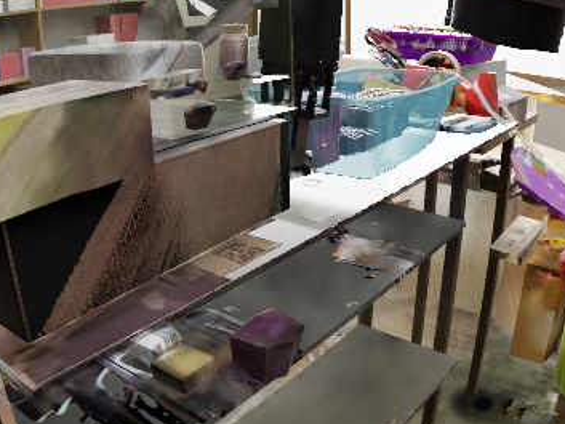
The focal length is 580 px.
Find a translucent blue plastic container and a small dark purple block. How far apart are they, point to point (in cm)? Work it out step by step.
Translucent blue plastic container: pixel (348, 128), depth ≈ 71.1 cm
Small dark purple block: pixel (269, 333), depth ≈ 74.0 cm
Difference in the image plane ≈ 27.6 cm
Depth difference = 74.0 − 71.1 = 2.9 cm
Straight-line distance = √(difference in the image plane² + depth difference²) = √(27.6² + 2.9²) = 27.8 cm
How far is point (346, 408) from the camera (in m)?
1.227
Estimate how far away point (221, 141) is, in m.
0.540
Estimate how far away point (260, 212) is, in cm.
61.4
